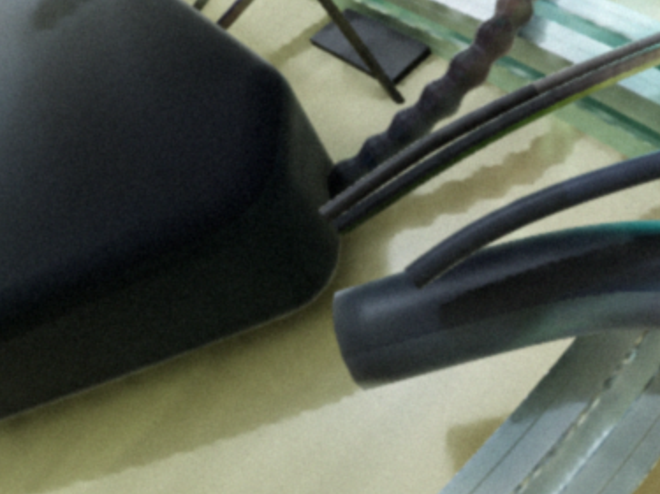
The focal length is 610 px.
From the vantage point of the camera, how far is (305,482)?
190 mm

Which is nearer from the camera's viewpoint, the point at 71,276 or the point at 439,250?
the point at 439,250

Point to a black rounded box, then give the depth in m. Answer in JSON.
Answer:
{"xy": [83, 206], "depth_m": 0.189}

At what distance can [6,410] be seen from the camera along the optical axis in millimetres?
229

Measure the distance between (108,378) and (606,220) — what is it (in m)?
0.193

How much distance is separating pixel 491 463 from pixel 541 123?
0.461 ft

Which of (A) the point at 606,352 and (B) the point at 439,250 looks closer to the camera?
(B) the point at 439,250

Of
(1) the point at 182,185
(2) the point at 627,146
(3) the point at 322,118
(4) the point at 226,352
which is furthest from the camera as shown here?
(3) the point at 322,118

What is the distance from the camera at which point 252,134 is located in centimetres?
17.8

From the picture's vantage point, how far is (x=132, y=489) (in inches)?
8.25

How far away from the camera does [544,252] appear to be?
127mm

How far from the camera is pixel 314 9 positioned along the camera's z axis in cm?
31.1

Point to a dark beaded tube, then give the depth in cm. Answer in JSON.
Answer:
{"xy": [474, 65], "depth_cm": 19.3}

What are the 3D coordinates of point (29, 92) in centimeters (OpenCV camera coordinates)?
(-13.5, -6.5, 24.3)

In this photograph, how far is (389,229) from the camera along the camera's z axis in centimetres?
22.6

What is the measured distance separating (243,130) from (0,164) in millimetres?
117

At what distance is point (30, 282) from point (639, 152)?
0.212 metres

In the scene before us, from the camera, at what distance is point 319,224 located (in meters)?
0.201

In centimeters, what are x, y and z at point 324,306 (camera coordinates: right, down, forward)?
(-0.2, 2.1, 22.0)
